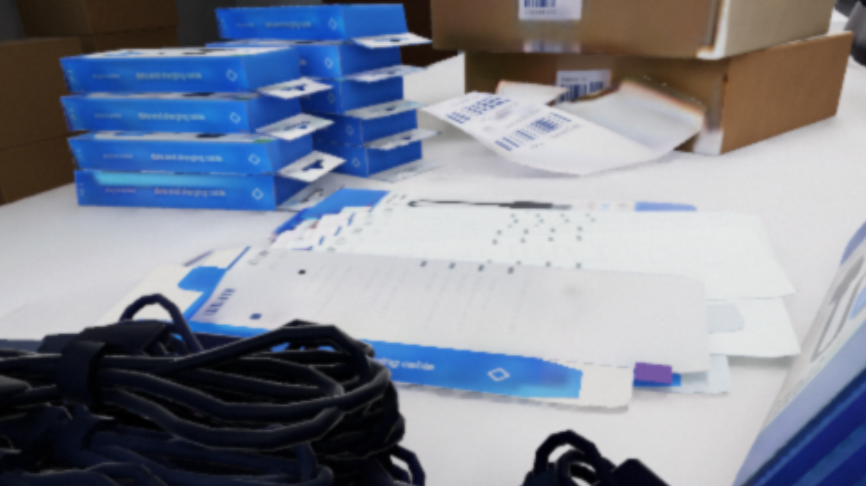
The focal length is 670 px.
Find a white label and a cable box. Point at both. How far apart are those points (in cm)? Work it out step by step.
White label: at (534, 136), depth ≈ 48.9 cm
Cable box: at (151, 155), depth ≈ 44.0 cm
Offset in the image plane ≈ 26.1 cm
Depth offset = 48.9 - 44.0 = 4.9 cm
Total distance = sqrt(offset in the image plane^2 + depth offset^2) = sqrt(26.1^2 + 4.9^2) = 26.6 cm
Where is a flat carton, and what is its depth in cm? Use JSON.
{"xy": [759, 330], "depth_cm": 24.4}
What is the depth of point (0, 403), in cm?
14.3
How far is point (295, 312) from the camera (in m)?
0.28
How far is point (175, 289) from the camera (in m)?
0.30
